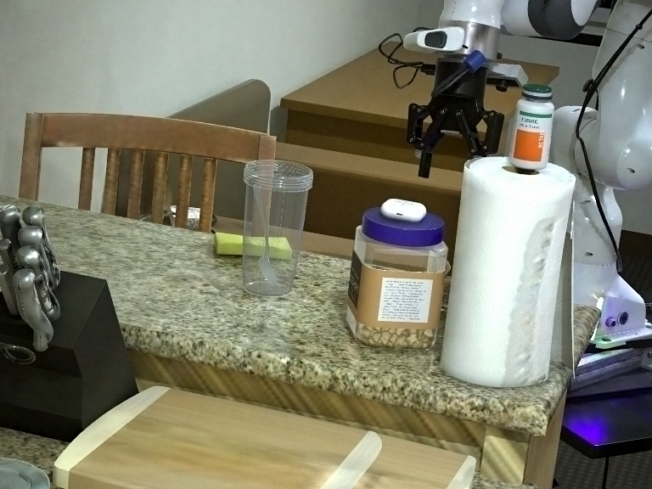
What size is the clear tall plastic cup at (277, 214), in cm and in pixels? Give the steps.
True size: about 20.3 cm
Edge pixels: (276, 297), (278, 160)
Apparent size = sqrt((278 - 276)^2 + (297 - 160)^2) = 137 px
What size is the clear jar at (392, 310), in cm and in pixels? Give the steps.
True size: about 14.7 cm
Edge pixels: (387, 348), (401, 246)
Apparent size = sqrt((401 - 387)^2 + (348 - 246)^2) = 103 px
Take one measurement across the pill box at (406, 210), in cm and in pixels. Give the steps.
True size: about 6.3 cm
Edge pixels: (381, 206), (426, 214)
Apparent size = sqrt((426 - 381)^2 + (214 - 206)^2) = 46 px
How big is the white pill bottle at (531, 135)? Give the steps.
True size: about 10.1 cm
Edge pixels: (527, 168), (537, 92)
Apparent size = sqrt((537 - 527)^2 + (168 - 92)^2) = 77 px
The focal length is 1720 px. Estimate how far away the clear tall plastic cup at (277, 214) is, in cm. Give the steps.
Depth = focal length * true size / apparent size = 1720 * 20.3 / 137 = 254.9 cm
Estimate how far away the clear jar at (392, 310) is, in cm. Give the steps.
Depth = focal length * true size / apparent size = 1720 * 14.7 / 103 = 245.5 cm
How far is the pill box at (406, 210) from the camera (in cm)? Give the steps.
Depth = focal length * true size / apparent size = 1720 * 6.3 / 46 = 235.6 cm
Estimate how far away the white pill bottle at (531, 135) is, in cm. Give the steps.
Depth = focal length * true size / apparent size = 1720 * 10.1 / 77 = 225.6 cm
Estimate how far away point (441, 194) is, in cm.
435.8
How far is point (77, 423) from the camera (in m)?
2.218
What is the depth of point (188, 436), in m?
2.236
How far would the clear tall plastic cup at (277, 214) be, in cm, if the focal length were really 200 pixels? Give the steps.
Depth = focal length * true size / apparent size = 200 * 20.3 / 137 = 29.6 cm
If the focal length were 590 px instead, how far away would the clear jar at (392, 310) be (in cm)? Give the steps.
Depth = focal length * true size / apparent size = 590 * 14.7 / 103 = 84.2 cm
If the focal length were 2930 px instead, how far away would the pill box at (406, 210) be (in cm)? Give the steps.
Depth = focal length * true size / apparent size = 2930 * 6.3 / 46 = 401.3 cm
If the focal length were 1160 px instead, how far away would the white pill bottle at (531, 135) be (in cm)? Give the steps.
Depth = focal length * true size / apparent size = 1160 * 10.1 / 77 = 152.2 cm
